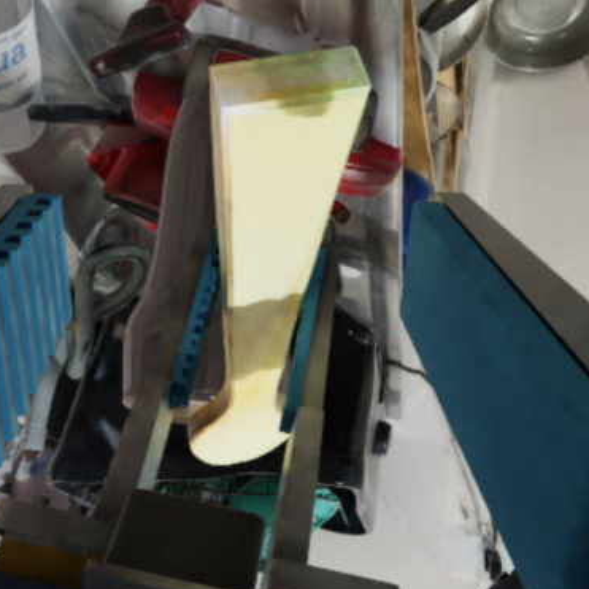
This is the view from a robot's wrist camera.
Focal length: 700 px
i need the depth for the grey looped tube seen at (80, 332)
A. 88.6 cm B. 185.0 cm
=> A
How far is pixel (338, 331) to the grey looped tube seen at (80, 332)?
A. 16.8 cm B. 33.5 cm
=> B
Give the depth of pixel (340, 78) relative to the camera.
A. 11.5 cm B. 7.1 cm C. 18.8 cm D. 4.3 cm
=> A
Give me the depth of pixel (338, 331).
A. 91.7 cm B. 131.7 cm
=> A
